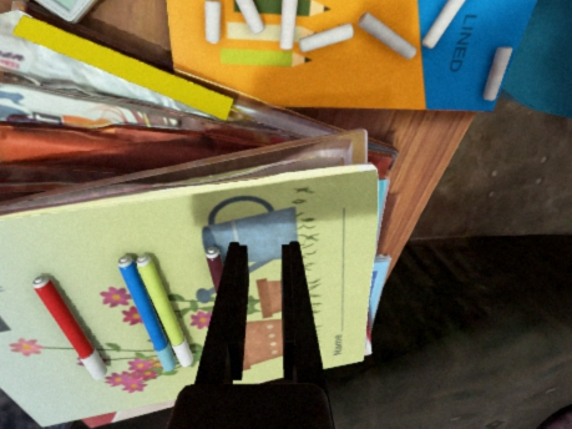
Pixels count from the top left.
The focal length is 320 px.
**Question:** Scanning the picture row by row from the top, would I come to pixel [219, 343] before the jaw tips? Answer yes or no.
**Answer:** No.

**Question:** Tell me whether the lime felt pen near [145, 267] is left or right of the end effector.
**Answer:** Left.

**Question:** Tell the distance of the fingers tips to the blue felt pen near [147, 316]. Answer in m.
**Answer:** Approx. 0.094 metres.

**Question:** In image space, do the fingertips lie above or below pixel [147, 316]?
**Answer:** Above.

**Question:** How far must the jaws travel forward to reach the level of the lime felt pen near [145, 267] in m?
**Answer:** Approx. 0.021 metres.

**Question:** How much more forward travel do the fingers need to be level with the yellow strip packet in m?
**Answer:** Approx. 0.098 metres.

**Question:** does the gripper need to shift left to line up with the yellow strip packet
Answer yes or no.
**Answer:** Yes.

